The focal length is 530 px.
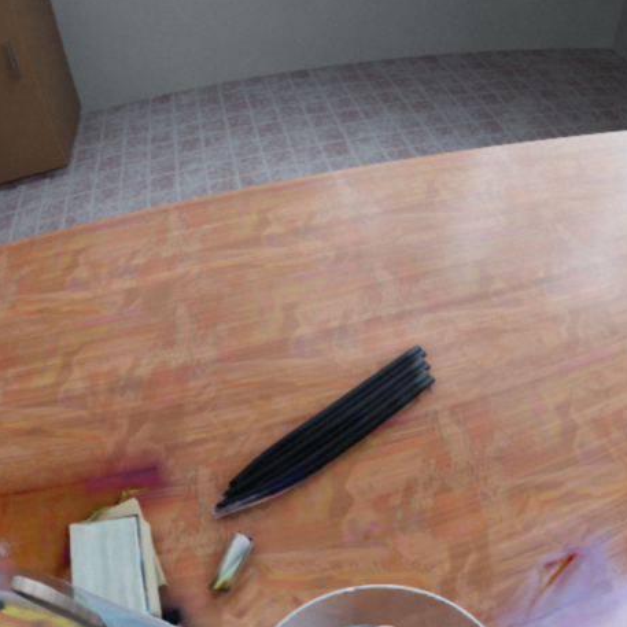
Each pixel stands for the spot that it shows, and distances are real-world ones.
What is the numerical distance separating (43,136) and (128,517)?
1750 mm

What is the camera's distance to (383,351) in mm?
348

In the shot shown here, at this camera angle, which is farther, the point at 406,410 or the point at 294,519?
the point at 406,410

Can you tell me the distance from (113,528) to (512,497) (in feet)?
0.721

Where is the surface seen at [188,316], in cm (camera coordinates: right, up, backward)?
(-8.9, -0.2, -37.4)

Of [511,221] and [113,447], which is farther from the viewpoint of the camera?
[511,221]

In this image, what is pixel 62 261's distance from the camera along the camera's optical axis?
0.416 metres

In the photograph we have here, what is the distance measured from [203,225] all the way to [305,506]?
24.7 centimetres

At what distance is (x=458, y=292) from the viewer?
14.75 inches

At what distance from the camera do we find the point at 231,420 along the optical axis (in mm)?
323

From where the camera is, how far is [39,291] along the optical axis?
0.396 metres

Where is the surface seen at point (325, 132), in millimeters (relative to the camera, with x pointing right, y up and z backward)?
(40, 644, -1827)

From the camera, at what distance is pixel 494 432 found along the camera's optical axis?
1.005 feet

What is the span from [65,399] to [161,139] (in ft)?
5.678

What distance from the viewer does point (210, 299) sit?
1.255 feet

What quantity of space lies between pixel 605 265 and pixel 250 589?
13.74 inches

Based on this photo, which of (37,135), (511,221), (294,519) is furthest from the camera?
(37,135)

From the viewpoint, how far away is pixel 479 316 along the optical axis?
0.361 metres

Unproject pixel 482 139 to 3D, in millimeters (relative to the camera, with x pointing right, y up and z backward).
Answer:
(602, 622, -1774)

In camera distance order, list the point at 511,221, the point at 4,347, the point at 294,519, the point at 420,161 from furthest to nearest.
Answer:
the point at 420,161, the point at 511,221, the point at 4,347, the point at 294,519

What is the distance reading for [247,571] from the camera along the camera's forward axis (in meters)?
0.265

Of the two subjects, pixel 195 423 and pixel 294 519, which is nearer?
pixel 294 519

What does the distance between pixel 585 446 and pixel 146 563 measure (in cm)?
26.1
